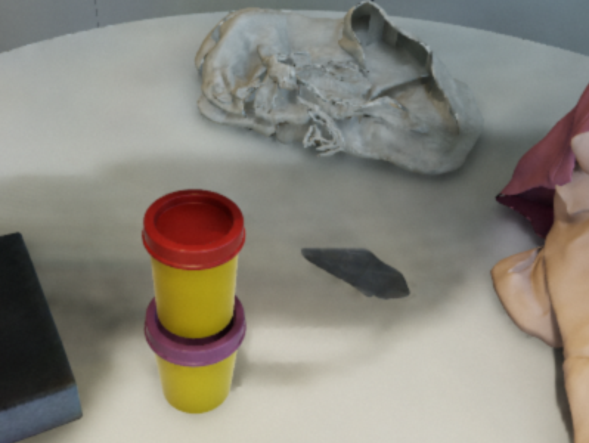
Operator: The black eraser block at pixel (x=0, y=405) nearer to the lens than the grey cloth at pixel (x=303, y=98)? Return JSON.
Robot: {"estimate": true}
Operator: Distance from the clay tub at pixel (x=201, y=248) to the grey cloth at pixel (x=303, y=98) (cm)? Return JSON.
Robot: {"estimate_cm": 27.6}
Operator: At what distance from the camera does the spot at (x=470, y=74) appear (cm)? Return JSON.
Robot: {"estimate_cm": 66.5}
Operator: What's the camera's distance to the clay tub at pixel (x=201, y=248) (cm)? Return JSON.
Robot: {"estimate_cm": 26.4}
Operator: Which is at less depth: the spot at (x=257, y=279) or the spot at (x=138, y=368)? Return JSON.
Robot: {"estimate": "spot at (x=138, y=368)"}
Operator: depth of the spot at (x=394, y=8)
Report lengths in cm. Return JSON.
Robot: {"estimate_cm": 118.2}
